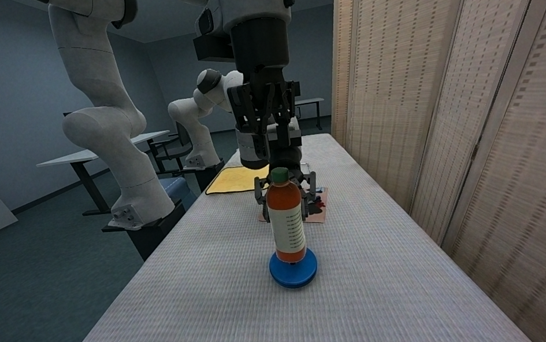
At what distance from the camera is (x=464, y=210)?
1.912 ft

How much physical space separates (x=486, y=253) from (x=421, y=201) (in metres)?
0.445

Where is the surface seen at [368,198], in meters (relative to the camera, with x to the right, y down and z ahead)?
(0.308, 0.087, 0.591)

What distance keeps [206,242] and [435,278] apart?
52.2cm

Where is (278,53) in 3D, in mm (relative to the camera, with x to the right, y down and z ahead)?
(7, -144, 225)

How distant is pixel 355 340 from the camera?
277 mm

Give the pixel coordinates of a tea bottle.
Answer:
[288, 194]

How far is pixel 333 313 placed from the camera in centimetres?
31.4

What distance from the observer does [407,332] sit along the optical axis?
0.906 ft

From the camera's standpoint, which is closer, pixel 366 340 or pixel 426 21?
pixel 366 340

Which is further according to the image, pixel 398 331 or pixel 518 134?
pixel 518 134

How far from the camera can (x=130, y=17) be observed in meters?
0.480

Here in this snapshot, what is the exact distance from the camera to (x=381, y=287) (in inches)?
13.34

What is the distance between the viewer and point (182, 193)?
0.921 m

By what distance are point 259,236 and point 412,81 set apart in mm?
1056

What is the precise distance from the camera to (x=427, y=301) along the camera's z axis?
0.307 metres

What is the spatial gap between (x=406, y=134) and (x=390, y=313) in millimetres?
1004

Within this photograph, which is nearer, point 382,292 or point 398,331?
point 398,331
